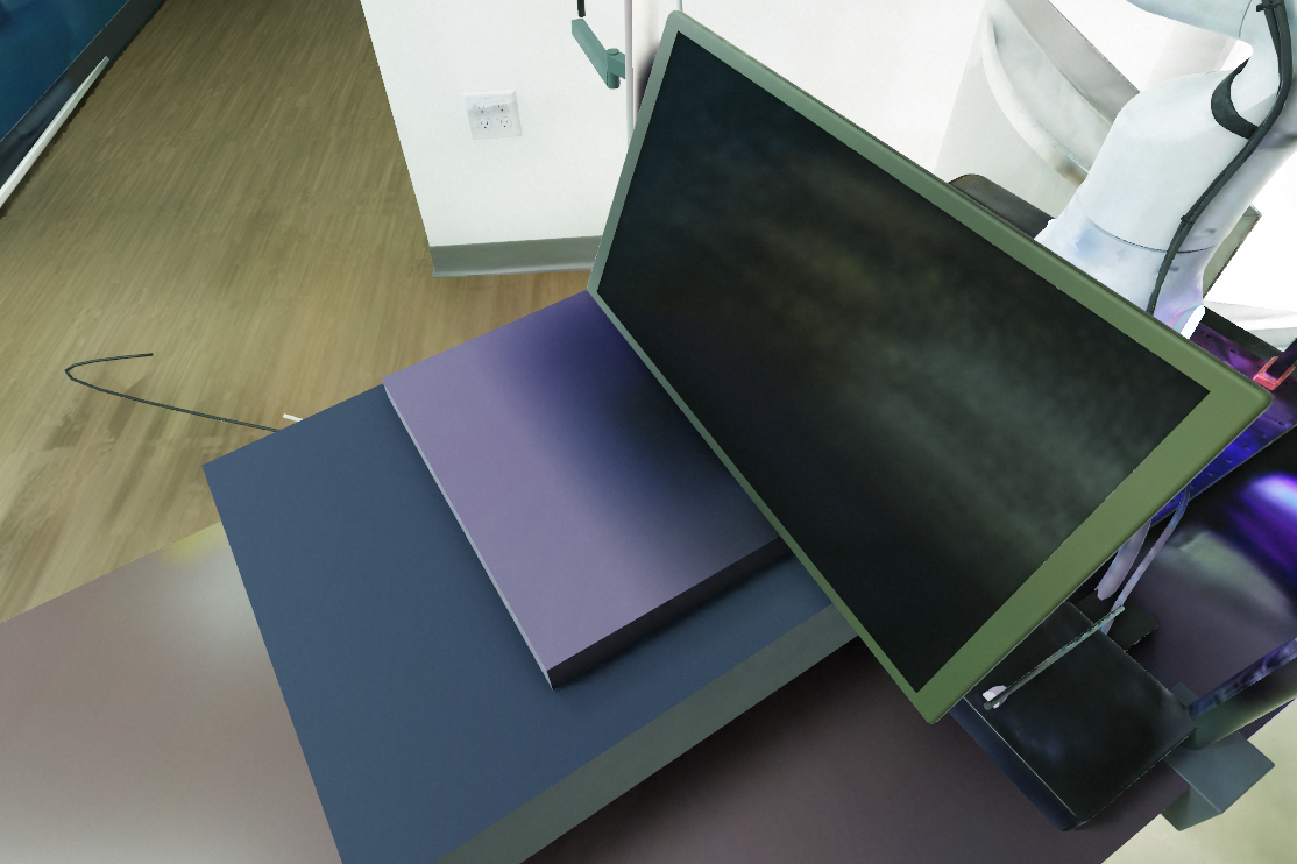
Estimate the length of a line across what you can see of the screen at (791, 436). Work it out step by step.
Real size ≈ 32.3 cm
Endpoints: (625, 648), (976, 201)
Size in the image = √((976 − 625)² + (648 − 201)²) = 568 px
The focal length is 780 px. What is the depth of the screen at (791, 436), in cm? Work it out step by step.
Distance = focal length × real size / size in the image = 780 × 32.3 / 568 = 44.4 cm
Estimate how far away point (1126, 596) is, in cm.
60.3
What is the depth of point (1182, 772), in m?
0.540
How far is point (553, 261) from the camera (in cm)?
211.3
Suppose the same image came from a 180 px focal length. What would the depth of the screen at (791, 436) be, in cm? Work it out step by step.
Distance = focal length × real size / size in the image = 180 × 32.3 / 568 = 10.2 cm
